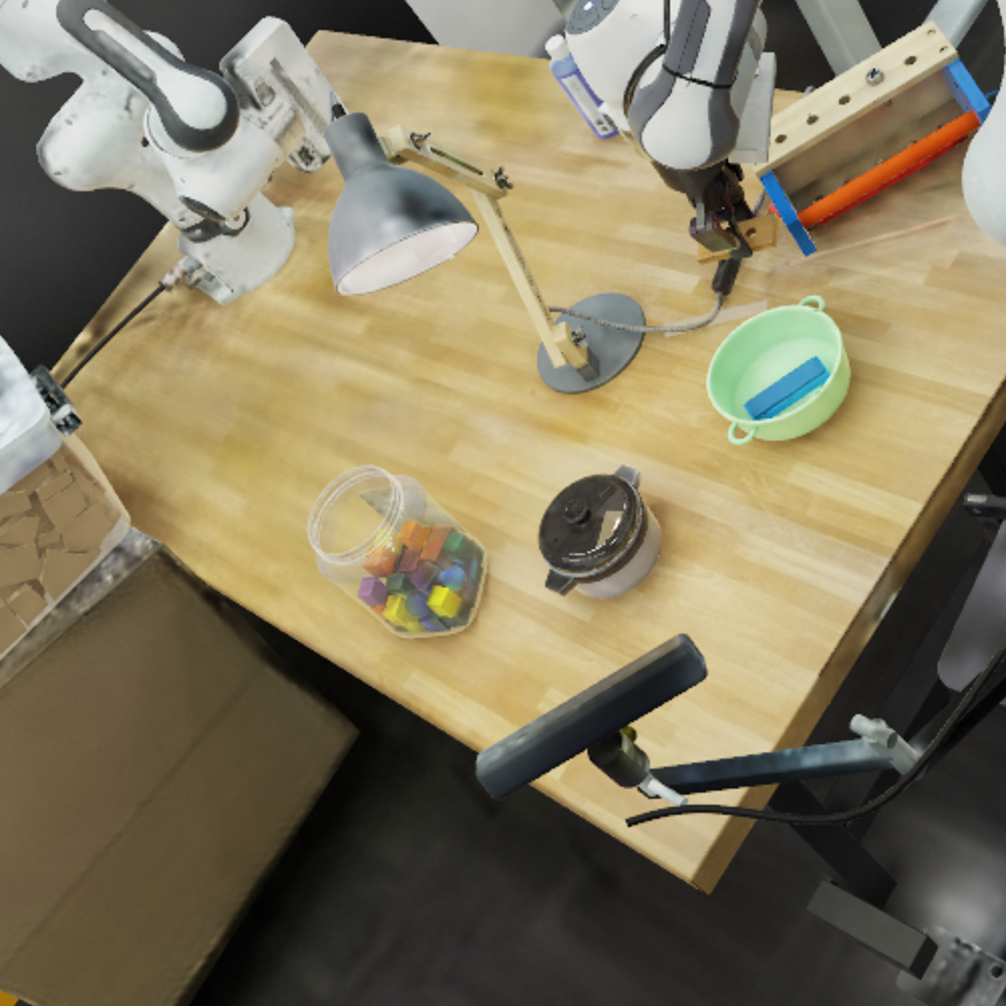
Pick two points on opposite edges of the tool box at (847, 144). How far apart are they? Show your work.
True size ≈ 25.0 cm
Edges: (771, 201), (961, 61)
Size in pixels = sqrt((961 - 771)^2 + (201 - 61)^2) = 236 px
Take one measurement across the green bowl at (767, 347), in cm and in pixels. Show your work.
True size ≈ 15.5 cm
Edges: (710, 397), (844, 352)
Size in pixels = sqrt((844 - 710)^2 + (397 - 352)^2) = 141 px
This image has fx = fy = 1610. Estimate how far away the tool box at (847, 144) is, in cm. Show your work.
Depth = focal length * true size / size in pixels = 1610 * 25.0 / 236 = 170.6 cm
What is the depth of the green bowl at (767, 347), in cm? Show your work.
Depth = focal length * true size / size in pixels = 1610 * 15.5 / 141 = 177.0 cm
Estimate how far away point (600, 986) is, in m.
2.35
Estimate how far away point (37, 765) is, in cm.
220.6
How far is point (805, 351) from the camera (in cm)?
177.8
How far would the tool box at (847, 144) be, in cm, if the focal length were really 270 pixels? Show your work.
Depth = focal length * true size / size in pixels = 270 * 25.0 / 236 = 28.6 cm
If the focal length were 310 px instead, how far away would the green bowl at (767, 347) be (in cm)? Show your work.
Depth = focal length * true size / size in pixels = 310 * 15.5 / 141 = 34.1 cm
